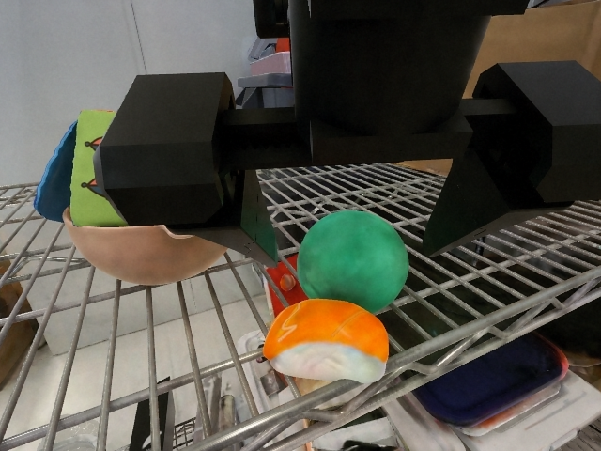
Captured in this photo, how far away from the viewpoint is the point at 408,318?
0.653 feet

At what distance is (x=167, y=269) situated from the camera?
0.745ft

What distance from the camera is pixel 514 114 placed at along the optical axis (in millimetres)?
120

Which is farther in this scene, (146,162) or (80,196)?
(80,196)

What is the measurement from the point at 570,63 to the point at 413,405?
620 mm

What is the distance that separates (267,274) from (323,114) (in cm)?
17.1

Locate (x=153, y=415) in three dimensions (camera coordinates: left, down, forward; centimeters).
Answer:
(6.4, 8.3, 15.1)

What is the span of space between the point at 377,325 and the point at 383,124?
0.340ft

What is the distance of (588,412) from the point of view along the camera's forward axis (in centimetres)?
56.1

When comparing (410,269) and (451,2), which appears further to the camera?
(410,269)

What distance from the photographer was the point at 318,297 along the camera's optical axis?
188mm

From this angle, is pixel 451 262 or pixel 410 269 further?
pixel 451 262

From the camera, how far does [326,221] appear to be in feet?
0.638

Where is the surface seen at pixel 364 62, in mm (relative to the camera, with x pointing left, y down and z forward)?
(-16, -40, 82)

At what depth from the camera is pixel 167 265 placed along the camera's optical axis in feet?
0.736

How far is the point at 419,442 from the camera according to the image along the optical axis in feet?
1.796

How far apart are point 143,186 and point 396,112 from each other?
0.257 ft
